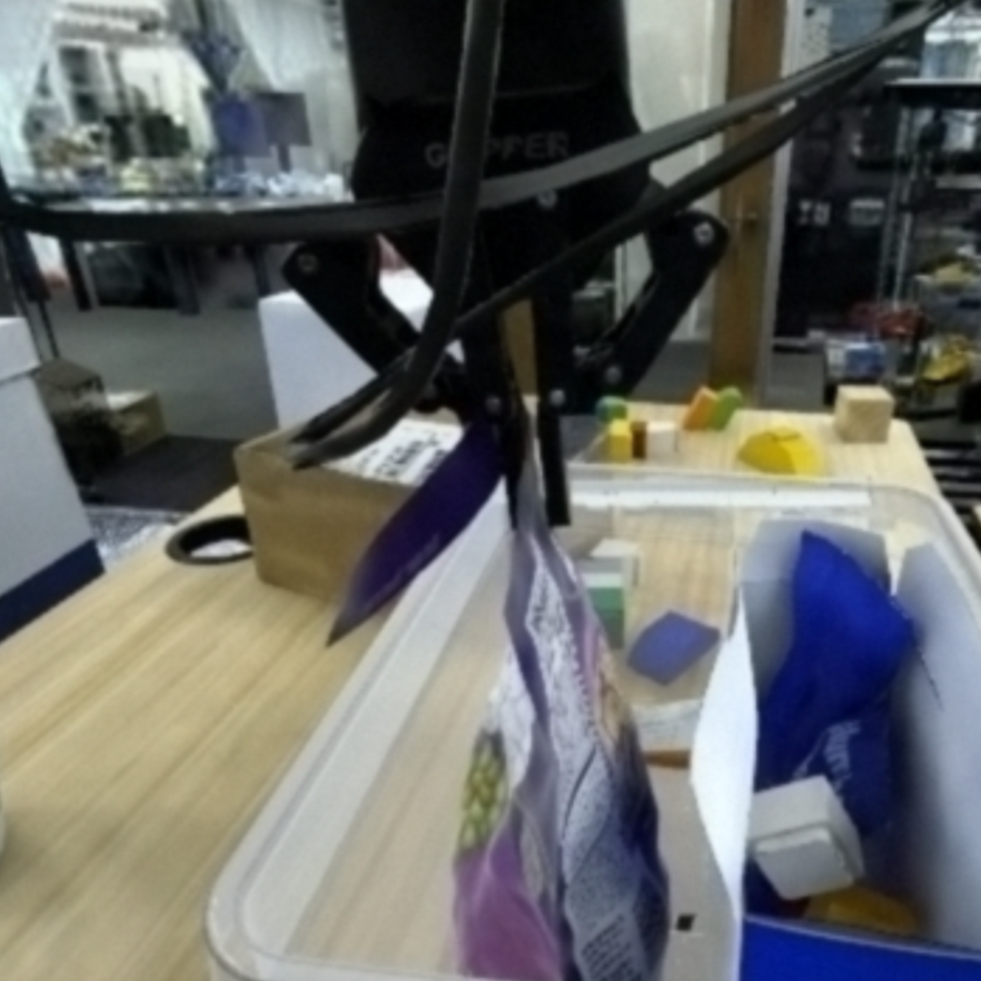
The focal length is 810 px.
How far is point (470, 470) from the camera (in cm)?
23.6
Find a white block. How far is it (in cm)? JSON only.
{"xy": [782, 839], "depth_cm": 27.7}
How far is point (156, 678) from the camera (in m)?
0.52
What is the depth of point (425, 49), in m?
0.19
